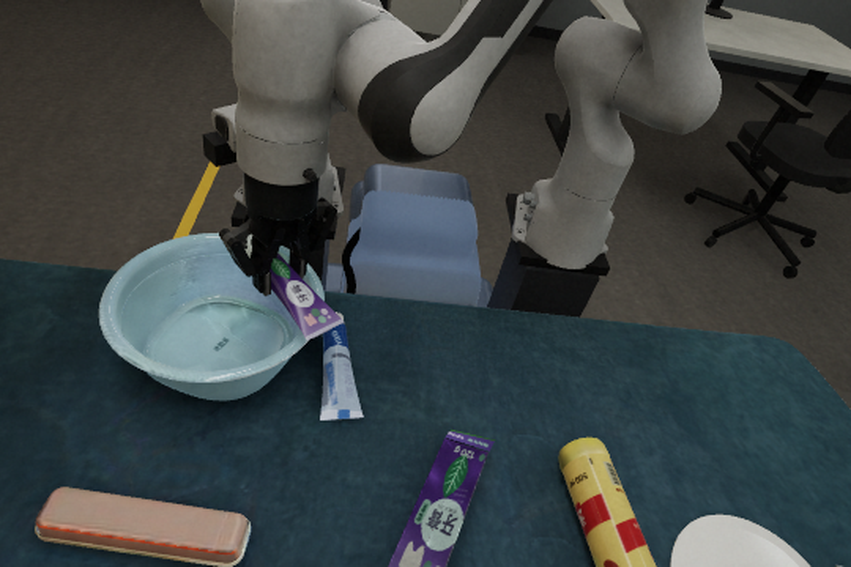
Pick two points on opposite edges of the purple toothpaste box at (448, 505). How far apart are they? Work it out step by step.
Physical size ≈ 5.5 cm
Endpoints: (419, 494), (466, 513)
Apparent size = √((466 − 419)² + (513 − 494)²) = 51 px
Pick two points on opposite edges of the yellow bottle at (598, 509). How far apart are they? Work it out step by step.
Physical size ≈ 6.0 cm
Endpoints: (578, 518), (627, 498)
Apparent size = √((627 − 578)² + (518 − 498)²) = 53 px
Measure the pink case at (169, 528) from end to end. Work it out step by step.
Physical size ≈ 19.7 cm
Endpoints: (41, 510), (245, 539)
Apparent size = √((245 − 41)² + (539 − 510)²) = 206 px
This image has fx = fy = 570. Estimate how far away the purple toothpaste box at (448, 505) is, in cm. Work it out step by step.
Distance = focal length × physical size / apparent size = 570 × 5.5 / 51 = 61.5 cm
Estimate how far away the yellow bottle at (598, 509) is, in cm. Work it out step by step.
Distance = focal length × physical size / apparent size = 570 × 6.0 / 53 = 64.5 cm
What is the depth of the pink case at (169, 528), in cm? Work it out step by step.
Distance = focal length × physical size / apparent size = 570 × 19.7 / 206 = 54.5 cm
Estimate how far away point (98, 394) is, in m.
0.68
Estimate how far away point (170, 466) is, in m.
0.63
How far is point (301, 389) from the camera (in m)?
0.74
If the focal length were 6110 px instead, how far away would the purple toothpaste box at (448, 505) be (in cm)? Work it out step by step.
Distance = focal length × physical size / apparent size = 6110 × 5.5 / 51 = 658.9 cm
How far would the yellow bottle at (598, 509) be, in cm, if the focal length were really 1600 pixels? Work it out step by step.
Distance = focal length × physical size / apparent size = 1600 × 6.0 / 53 = 181.1 cm
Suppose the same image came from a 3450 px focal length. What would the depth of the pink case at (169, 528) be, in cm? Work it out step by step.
Distance = focal length × physical size / apparent size = 3450 × 19.7 / 206 = 329.9 cm
